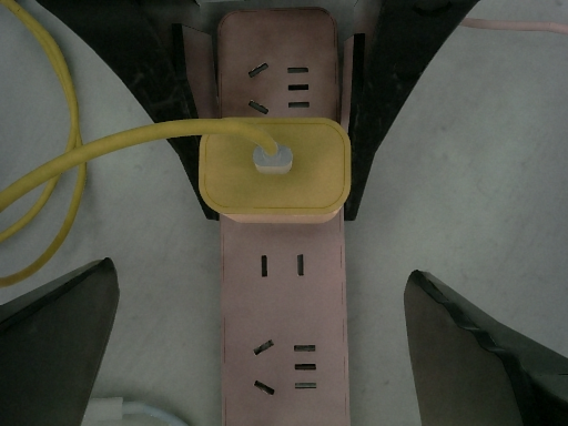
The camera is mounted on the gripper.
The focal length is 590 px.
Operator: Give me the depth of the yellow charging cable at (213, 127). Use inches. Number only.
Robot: 4.8
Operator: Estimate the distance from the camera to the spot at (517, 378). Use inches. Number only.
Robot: 3.2
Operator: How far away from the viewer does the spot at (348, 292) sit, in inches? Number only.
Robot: 9.1
